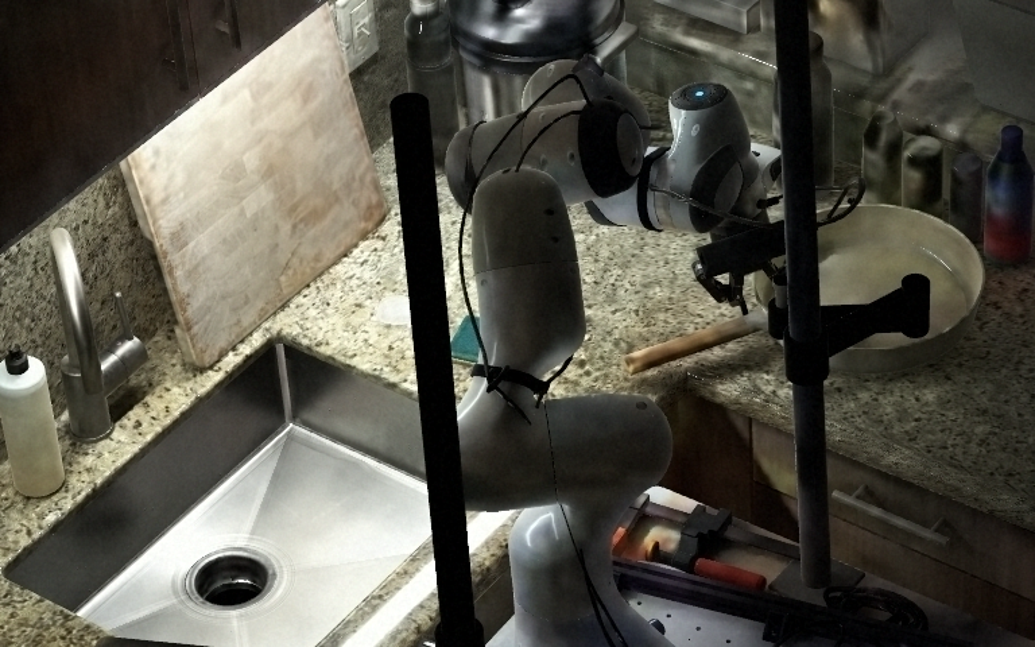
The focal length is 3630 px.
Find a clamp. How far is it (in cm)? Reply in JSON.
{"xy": [710, 525], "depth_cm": 422.6}
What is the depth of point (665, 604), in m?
4.145
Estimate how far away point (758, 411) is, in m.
4.408
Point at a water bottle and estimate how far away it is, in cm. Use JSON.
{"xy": [1003, 194], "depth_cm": 449.5}
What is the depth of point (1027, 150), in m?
4.549
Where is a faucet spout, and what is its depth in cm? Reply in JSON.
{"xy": [65, 250], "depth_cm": 412.3}
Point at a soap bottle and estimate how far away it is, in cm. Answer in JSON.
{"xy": [20, 406], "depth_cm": 424.1}
